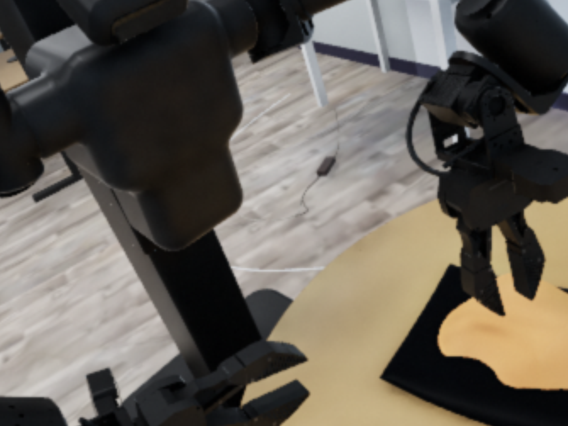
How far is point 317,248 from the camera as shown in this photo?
2324 millimetres

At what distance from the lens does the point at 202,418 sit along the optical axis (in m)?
0.557

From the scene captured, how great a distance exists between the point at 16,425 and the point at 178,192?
470 millimetres

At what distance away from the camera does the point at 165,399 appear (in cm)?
55.5

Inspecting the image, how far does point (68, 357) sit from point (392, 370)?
1772 millimetres

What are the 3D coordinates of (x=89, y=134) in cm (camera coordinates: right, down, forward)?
(-26.4, -10.5, 75.0)

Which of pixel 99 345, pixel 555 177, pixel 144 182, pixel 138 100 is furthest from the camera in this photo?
pixel 99 345

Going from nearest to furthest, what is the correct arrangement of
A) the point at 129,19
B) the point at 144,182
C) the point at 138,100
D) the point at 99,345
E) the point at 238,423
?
the point at 238,423
the point at 129,19
the point at 138,100
the point at 144,182
the point at 99,345

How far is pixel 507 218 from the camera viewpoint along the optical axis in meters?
0.624

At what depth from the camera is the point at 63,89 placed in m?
0.714

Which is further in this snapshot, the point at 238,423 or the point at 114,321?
the point at 114,321

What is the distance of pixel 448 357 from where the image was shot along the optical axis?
0.797 meters

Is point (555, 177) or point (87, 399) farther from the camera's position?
point (87, 399)

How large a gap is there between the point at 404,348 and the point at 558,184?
0.381 meters

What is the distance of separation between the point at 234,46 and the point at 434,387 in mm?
560

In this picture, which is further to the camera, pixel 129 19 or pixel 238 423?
pixel 129 19

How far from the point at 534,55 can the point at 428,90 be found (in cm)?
10.6

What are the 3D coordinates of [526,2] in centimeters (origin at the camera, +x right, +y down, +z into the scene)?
(23.2, -20.2, 56.1)

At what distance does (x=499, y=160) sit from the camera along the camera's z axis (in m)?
0.573

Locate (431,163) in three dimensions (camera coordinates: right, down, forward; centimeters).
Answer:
(65.4, -22.0, 259.2)

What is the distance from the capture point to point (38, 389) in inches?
83.03

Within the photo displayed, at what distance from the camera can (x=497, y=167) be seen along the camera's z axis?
0.578 metres

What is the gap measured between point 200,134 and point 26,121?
250 mm
